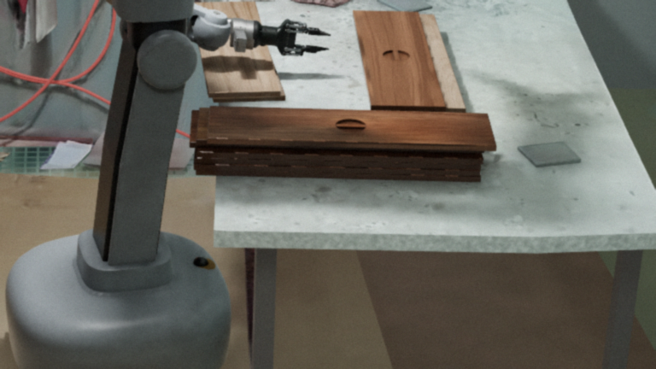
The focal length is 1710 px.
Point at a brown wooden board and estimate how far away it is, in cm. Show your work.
Pixel: (304, 122)
Opposite edges: (208, 124), (492, 132)
Apparent size = sqrt((492 - 208)**2 + (132 - 124)**2) = 284 px
True size ~ 65.0 cm
Distance = focal length * true size / apparent size = 1710 * 65.0 / 284 = 391.4 cm
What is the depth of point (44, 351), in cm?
421.2
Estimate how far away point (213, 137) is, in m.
3.83
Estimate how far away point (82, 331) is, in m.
4.19
